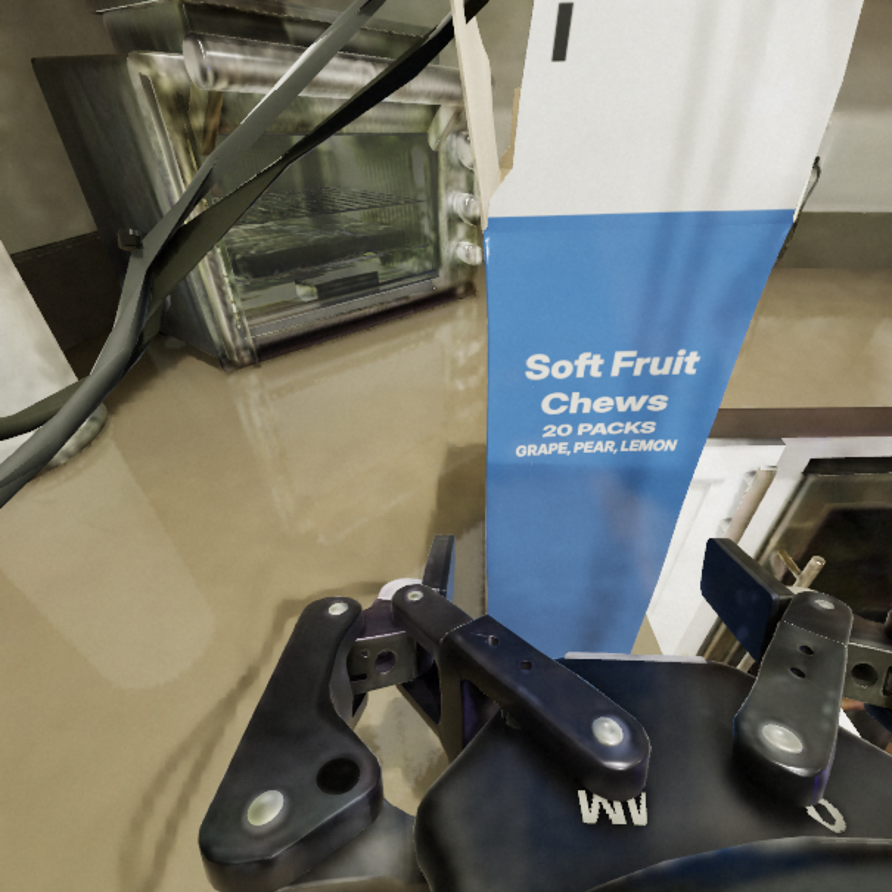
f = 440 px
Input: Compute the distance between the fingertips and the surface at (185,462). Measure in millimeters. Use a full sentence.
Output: The surface at (185,462) sits 357 millimeters from the gripper's fingertips.
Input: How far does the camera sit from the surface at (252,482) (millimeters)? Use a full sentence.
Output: The distance between the lens and the surface at (252,482) is 360 millimeters.
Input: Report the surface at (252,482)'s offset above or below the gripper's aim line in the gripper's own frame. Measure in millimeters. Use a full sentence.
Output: The up/down move of the end effector in its own frame that lines it up with the surface at (252,482) is 37 millimeters down.
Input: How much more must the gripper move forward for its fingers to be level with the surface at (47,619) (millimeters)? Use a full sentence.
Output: In the pointing direction, the distance still to close between the jaws and the surface at (47,619) is 56 millimeters.
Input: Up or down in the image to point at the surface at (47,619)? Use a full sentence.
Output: In the wrist camera frame, the gripper points at the surface at (47,619) by going down.
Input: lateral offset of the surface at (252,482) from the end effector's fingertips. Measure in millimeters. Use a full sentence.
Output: The arm's lateral step to align the jaws with the surface at (252,482) is 223 millimeters left.
